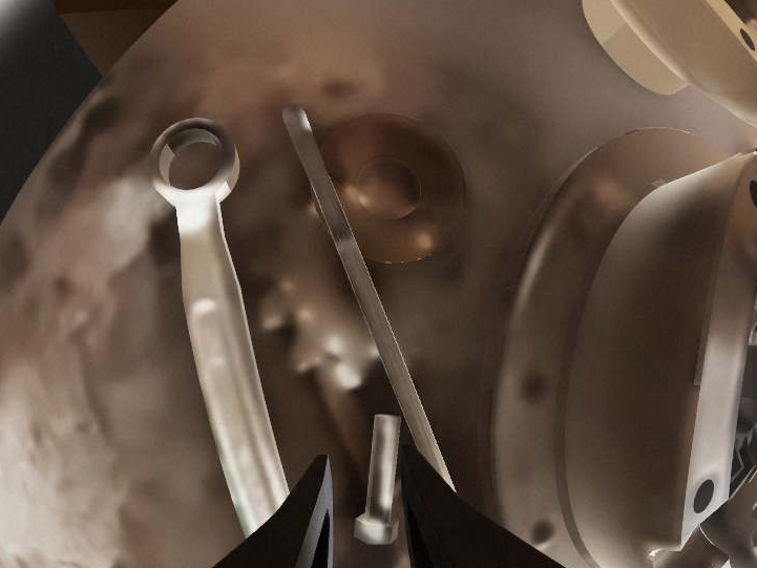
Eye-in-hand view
Measure the gap from the fingertips to the dished washer at (447, 208).
Answer:
0.081 metres
Tell me how far the end effector's fingertips are from point (530, 260).
Answer:
0.074 metres
Point (226, 249) — how much sideways and how much up or down to line up?
Answer:
left: 0.037 metres, up: 0.055 metres
For this image, determine the depth of point (226, 249).
Answer:
0.111 metres
